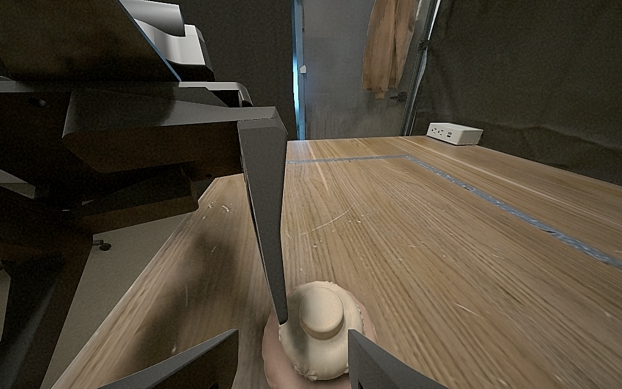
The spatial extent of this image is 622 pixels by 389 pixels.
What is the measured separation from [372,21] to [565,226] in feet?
5.49

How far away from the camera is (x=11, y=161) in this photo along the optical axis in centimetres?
7.4

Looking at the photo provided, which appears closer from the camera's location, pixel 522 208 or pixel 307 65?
pixel 522 208

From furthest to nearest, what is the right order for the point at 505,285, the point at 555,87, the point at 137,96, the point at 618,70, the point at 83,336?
1. the point at 83,336
2. the point at 555,87
3. the point at 618,70
4. the point at 505,285
5. the point at 137,96

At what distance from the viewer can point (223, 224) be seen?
0.24 meters

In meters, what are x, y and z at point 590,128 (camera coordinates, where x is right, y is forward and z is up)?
(0.534, 0.347, 0.126)

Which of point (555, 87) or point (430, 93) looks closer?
point (555, 87)

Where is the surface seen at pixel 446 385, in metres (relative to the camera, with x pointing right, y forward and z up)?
(0.081, 0.109, -0.114)

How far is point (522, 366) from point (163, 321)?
0.820ft

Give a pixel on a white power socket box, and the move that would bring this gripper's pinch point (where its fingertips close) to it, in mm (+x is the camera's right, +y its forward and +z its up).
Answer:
[441,134], offset (440, 533, 256)

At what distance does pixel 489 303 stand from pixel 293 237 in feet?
0.61

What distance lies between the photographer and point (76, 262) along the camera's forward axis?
3.30 inches

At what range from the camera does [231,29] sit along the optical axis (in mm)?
1284

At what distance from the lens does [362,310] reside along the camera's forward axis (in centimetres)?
13.0

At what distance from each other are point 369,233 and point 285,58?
1.67 m

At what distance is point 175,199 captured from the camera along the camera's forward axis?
3.90 inches

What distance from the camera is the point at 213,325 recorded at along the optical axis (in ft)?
0.45

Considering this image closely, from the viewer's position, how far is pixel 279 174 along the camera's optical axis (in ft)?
0.24
